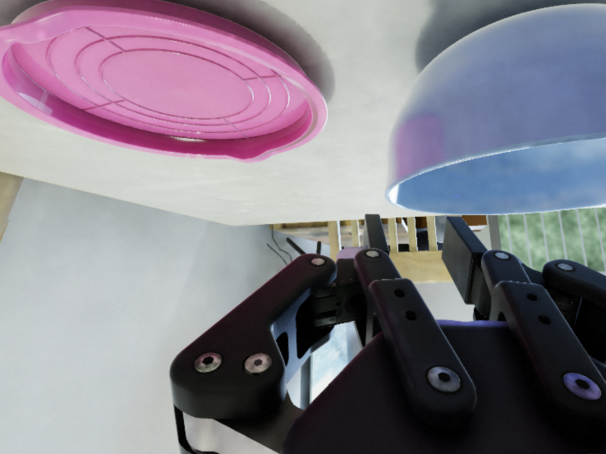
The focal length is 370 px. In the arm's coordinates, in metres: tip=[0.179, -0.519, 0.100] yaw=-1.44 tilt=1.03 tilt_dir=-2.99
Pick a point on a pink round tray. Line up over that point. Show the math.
Pink round tray: pixel (120, 85)
Going straight down, the gripper lands at: (405, 113)
Error right in the picture ≈ -0.163 m
Error up in the picture ≈ -0.027 m (measured in the arm's xy plane; from this camera angle, the point appears above the landing spot)
Picture right, in the arm's axes = (cos(yaw), sin(yaw)) = (cos(-1.44), sin(-1.44)) = (0.130, -0.991)
Picture up, in the arm's axes = (-sin(yaw), cos(yaw)) = (0.991, 0.130)
Move = error right · picture right + error up · picture up = -0.163 · (0.130, -0.991) + (-0.027) · (0.991, 0.130) = (-0.048, 0.158) m
New position = tip + move = (0.179, -0.519) + (-0.048, 0.158) = (0.131, -0.361) m
Length of the move = √((-0.048)² + 0.158²) = 0.165 m
Lined up to begin with (within 0.02 m)? 0.165 ≥ 0.02, so no
